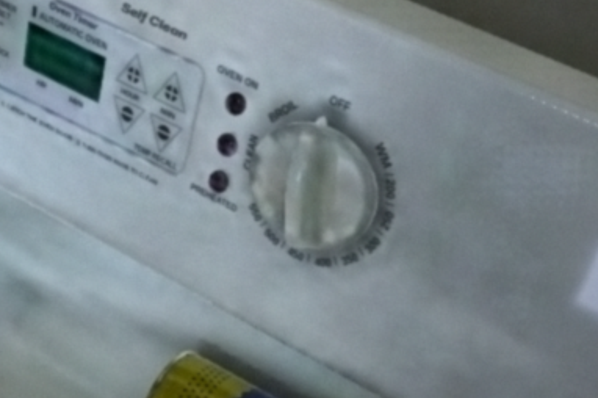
Not the length, the width: how wide is the oven knob? Report lengths in millimetres. Number only. Answer: 56
Camera-to-oven knob range? Report lengths in millimetres. Number only. Answer: 368
